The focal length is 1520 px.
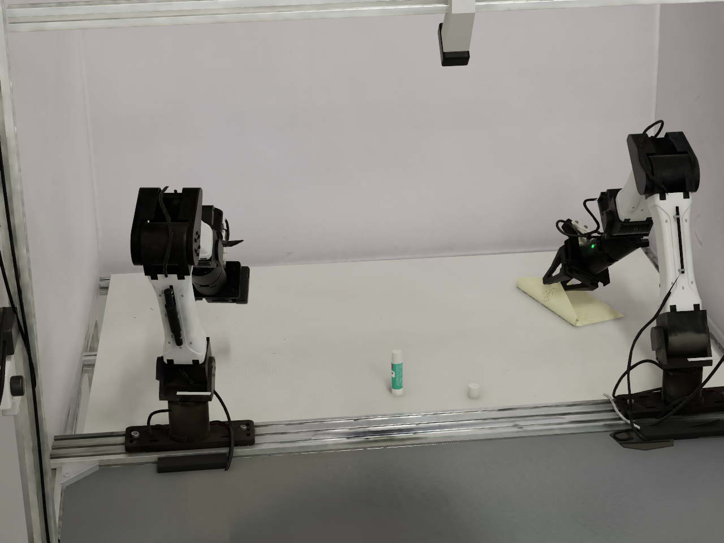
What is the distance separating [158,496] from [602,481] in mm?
667

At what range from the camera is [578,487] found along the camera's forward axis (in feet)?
7.453

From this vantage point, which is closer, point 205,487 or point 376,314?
point 205,487

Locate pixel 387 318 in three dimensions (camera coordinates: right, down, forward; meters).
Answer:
(0.048, 0.089, 2.870)

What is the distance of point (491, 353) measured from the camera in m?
2.718

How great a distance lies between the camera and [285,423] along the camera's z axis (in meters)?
2.454

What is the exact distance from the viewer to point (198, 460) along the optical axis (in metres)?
2.353

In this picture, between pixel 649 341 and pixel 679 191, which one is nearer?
pixel 679 191

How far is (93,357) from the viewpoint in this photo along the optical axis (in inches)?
109.49

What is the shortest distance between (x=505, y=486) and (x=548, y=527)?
13.0 centimetres

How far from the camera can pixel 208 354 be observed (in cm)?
236.9

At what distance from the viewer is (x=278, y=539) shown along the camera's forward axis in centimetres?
215.5

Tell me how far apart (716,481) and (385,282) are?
945 millimetres

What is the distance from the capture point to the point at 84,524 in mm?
2205

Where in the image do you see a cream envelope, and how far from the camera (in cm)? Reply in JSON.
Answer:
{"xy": [563, 305], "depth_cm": 285.5}

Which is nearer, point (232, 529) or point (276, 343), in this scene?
point (232, 529)

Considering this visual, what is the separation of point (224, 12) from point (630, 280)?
1.347 m

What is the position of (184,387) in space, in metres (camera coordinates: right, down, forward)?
(-0.279, 0.182, 2.389)
